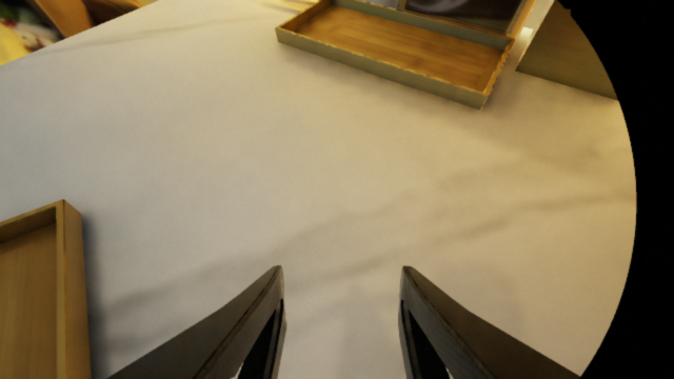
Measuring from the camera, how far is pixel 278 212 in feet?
0.726

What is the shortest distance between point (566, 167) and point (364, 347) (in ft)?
0.784

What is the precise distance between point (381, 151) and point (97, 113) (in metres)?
0.302

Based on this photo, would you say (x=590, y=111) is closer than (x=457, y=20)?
Yes

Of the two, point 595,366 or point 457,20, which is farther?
point 457,20

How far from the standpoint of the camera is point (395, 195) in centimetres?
23.1

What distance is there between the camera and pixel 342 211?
0.729ft

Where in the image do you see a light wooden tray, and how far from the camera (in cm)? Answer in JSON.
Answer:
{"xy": [388, 46], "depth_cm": 36.4}

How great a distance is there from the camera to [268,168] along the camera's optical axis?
0.248 m

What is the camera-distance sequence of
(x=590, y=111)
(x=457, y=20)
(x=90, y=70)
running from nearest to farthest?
1. (x=590, y=111)
2. (x=90, y=70)
3. (x=457, y=20)

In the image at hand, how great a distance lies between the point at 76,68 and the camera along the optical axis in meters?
0.340

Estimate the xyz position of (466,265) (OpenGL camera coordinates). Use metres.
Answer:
(0.092, -0.055, -0.196)

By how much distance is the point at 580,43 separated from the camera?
0.291 meters

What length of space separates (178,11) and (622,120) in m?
0.610

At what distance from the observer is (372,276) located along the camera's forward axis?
19.1 cm

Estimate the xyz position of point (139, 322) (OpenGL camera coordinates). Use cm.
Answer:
(-12.5, -8.4, -17.4)

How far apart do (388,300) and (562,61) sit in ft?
1.100

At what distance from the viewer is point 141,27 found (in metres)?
0.404
